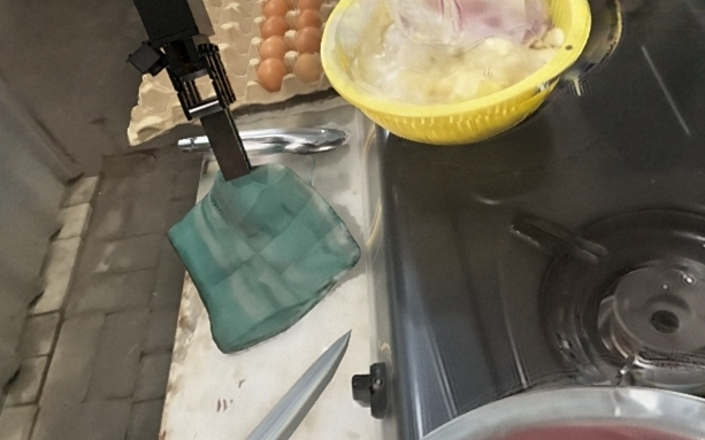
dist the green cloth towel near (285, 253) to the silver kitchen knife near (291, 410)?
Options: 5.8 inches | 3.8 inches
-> 5.8 inches
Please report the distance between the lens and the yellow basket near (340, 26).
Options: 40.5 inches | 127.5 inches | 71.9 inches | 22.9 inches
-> 22.9 inches
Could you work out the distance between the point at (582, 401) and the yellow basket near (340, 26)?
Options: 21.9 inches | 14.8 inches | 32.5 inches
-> 14.8 inches
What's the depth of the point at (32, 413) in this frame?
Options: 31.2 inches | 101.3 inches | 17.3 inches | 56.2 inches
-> 56.2 inches
